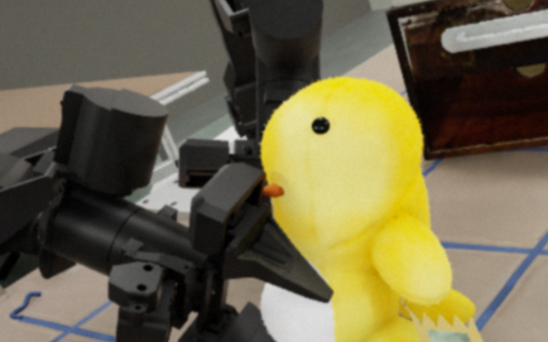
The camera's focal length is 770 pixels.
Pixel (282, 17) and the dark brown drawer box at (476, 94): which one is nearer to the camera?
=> pixel (282, 17)
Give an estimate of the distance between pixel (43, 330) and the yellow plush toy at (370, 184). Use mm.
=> 569 mm
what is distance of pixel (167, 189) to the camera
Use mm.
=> 1238 mm
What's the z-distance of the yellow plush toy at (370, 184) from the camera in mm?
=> 533 mm
